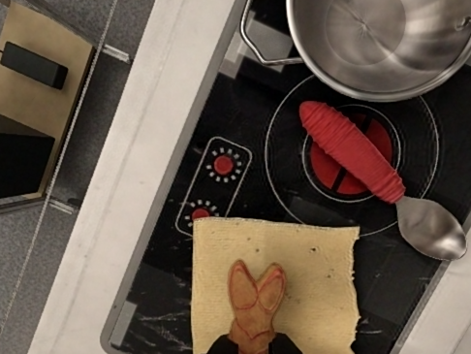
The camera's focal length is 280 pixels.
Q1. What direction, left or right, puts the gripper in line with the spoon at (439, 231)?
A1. Right.

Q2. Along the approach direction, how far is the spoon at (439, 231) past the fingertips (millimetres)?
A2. 7mm.

